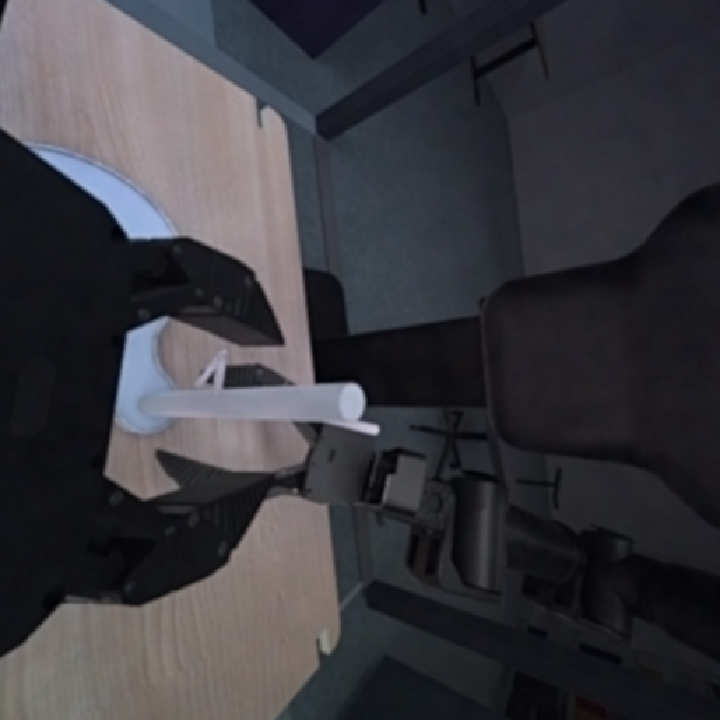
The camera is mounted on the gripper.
Q: How far are the white stand at <160, 394> and the surface at <713, 618> from each other? Reply in plain English.
A: approx 572 mm
Q: What distance is the surface at <713, 618> from the camera at? Reply in plain English.
A: I'd estimate 308 mm.
Q: which of the surface at <703, 504> and the surface at <318, 428> does the camera see from farther away
Reply in plain English.
A: The more distant is the surface at <318, 428>.
Q: please estimate depth for the surface at <362, 229>
Reply in plain English.
A: 1677 mm or so.
Q: Check which of the surface at <312, 185> and the white stand at <160, 394> is farther from the camera. Reply in plain English.
A: The surface at <312, 185> is farther.
